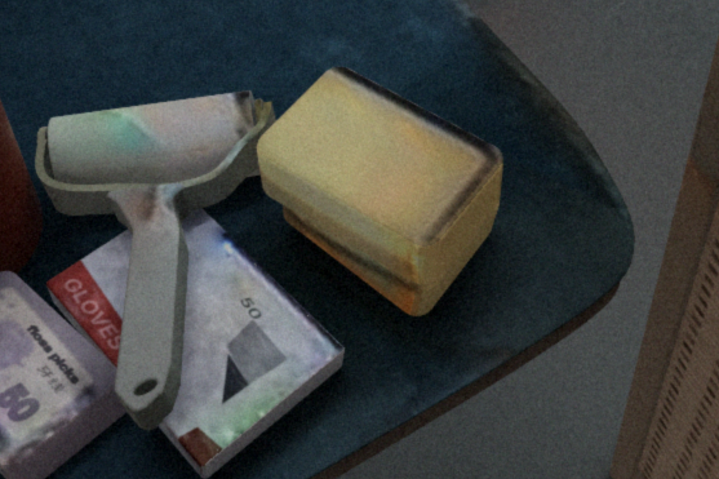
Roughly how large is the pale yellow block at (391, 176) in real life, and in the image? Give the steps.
True span ≈ 11.0 cm
Endpoints: (284, 113), (478, 228)
Span in pixels = √((478 − 284)² + (228 − 113)²) = 226 px
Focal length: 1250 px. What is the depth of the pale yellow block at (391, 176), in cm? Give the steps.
Depth = focal length × true span / span in pixels = 1250 × 11.0 / 226 = 60.8 cm
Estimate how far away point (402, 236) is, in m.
0.576
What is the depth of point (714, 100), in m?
0.780
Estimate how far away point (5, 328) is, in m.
0.594
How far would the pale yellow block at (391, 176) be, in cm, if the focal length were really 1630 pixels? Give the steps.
Depth = focal length × true span / span in pixels = 1630 × 11.0 / 226 = 79.3 cm
